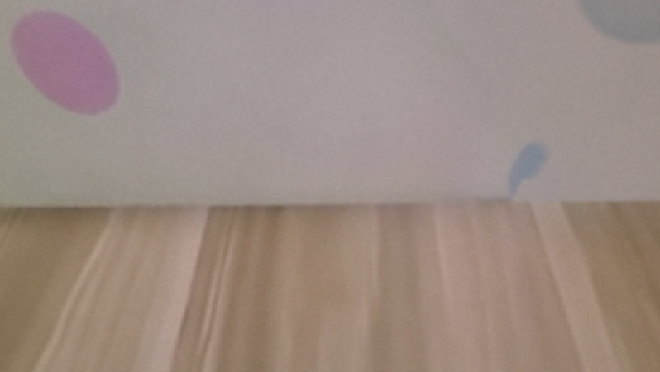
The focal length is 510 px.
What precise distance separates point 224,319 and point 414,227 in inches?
4.82

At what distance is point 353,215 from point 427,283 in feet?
0.212

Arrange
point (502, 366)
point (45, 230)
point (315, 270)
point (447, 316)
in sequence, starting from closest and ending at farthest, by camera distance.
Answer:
point (502, 366) < point (447, 316) < point (315, 270) < point (45, 230)

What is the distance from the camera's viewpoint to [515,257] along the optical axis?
29.2 cm

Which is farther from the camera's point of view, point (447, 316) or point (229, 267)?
point (229, 267)

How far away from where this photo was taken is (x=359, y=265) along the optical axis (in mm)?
292

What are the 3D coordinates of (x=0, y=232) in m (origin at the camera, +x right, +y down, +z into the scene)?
(-0.199, 0.029, 0.321)

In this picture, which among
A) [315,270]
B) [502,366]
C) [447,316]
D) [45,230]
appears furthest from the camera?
[45,230]

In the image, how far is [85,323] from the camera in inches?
10.81

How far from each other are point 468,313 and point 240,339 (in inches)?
4.74

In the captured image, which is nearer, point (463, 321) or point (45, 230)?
point (463, 321)

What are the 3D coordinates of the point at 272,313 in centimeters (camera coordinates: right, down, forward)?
(-3.1, 6.8, 27.3)

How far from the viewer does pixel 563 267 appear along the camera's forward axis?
28.5cm

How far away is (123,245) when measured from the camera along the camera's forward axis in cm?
31.0

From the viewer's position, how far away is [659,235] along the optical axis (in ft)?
0.977

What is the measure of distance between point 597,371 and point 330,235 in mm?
159

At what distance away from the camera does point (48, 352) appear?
26.4 centimetres

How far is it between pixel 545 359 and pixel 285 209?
6.72 inches

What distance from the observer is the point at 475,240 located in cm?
30.1

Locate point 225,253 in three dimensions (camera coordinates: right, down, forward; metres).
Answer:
(-0.060, 0.040, 0.302)

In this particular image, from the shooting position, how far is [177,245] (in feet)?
1.010

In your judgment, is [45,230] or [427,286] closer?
[427,286]
